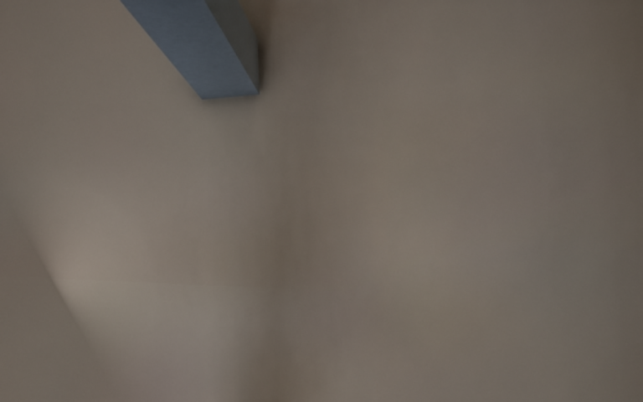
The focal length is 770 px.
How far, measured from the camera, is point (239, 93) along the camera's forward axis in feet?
2.158

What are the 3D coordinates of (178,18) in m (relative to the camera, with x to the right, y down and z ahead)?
(-0.094, -0.120, 0.508)

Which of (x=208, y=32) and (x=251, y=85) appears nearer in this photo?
(x=208, y=32)

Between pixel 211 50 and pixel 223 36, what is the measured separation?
2.7 centimetres

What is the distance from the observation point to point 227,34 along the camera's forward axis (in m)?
0.548

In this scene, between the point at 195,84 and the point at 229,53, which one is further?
the point at 195,84

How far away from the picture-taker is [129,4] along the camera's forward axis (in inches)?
19.13

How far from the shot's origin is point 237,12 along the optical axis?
59.1cm

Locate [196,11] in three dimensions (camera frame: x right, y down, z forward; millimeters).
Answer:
(-81, -123, 500)

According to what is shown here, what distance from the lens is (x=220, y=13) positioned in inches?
20.90

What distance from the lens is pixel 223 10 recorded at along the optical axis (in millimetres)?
540

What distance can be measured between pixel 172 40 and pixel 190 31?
0.81 inches

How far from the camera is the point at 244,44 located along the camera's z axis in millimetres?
609

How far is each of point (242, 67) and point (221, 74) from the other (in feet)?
0.075

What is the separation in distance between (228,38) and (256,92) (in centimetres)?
10.8

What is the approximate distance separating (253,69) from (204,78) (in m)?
0.045

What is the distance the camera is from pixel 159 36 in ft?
1.756

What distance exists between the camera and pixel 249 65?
2.046 feet

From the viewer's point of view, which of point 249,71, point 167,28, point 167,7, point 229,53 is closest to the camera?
point 167,7

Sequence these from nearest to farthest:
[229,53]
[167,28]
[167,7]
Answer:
1. [167,7]
2. [167,28]
3. [229,53]

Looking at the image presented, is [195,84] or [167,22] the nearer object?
[167,22]

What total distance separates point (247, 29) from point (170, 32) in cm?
11.0

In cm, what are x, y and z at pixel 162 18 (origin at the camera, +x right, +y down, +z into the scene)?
(-10.4, -12.0, 50.8)
